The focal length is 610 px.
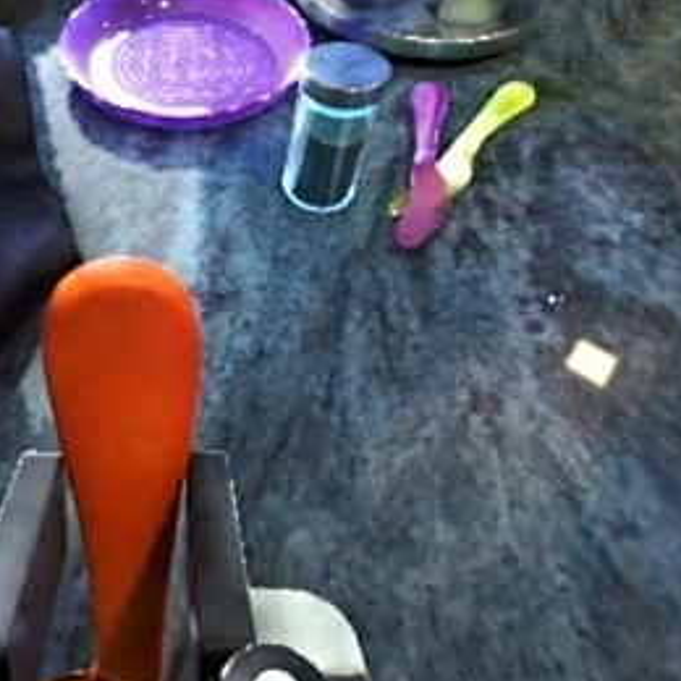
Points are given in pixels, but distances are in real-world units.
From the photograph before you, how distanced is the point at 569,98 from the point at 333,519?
1.168 feet

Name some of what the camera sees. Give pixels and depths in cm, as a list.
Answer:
- orange plastic knife [106, 425]: 9.1 cm
- pepper container [320, 176]: 34.6 cm
- purple plastic plate [216, 77]: 42.2 cm

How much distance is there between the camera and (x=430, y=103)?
434mm

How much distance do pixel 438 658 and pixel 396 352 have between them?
12.8cm

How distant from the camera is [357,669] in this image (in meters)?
0.08

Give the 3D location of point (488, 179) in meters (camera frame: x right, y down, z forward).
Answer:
(0.084, -0.108, 0.417)

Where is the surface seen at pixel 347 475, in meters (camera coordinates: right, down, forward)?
(-0.005, 0.054, 0.297)

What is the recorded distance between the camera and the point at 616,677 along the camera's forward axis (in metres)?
0.28

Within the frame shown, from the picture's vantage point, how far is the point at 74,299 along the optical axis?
79 millimetres

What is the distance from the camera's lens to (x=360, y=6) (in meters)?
0.46

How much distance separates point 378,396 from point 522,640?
102 mm

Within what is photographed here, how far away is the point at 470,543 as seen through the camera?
0.970ft

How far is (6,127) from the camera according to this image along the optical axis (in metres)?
0.34

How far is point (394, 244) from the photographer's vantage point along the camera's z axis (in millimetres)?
373
